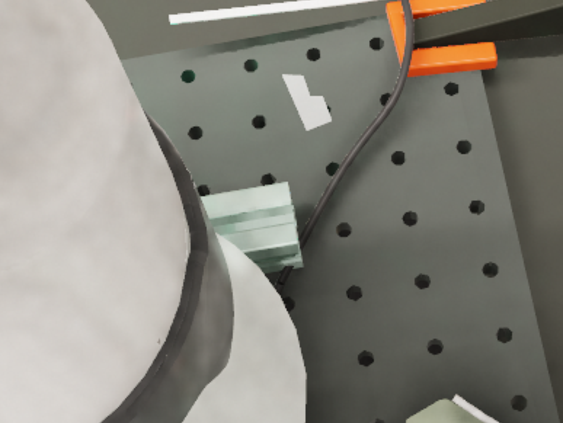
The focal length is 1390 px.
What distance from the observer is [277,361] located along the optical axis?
0.447m

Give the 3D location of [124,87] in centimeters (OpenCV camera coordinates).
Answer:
(-3.2, -2.5, 28.2)

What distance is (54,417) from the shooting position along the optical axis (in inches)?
12.10

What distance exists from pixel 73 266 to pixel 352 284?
25.8 cm

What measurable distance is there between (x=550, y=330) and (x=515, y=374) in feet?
0.091

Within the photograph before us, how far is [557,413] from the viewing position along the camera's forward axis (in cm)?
50.1

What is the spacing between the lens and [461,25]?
1.751ft

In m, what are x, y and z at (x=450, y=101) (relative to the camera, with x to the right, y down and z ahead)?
(0.066, -0.043, 0.538)

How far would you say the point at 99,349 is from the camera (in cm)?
29.9

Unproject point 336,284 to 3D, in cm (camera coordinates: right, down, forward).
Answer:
(2.1, 2.7, 51.5)

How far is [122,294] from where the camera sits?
0.295 meters

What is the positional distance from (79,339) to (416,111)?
0.276 m

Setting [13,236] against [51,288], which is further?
[51,288]

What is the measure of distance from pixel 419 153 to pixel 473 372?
89 mm

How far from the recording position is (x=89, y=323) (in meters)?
0.286

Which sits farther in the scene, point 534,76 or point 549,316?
point 534,76

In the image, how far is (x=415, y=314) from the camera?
1.664ft

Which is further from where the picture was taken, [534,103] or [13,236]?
[534,103]

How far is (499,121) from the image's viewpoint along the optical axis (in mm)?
547

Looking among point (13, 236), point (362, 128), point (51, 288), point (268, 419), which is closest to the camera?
point (13, 236)

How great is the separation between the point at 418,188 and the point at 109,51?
260mm

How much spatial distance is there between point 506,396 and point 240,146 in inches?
5.54

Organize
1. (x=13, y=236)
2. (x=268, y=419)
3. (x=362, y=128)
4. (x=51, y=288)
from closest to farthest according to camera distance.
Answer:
(x=13, y=236)
(x=51, y=288)
(x=268, y=419)
(x=362, y=128)
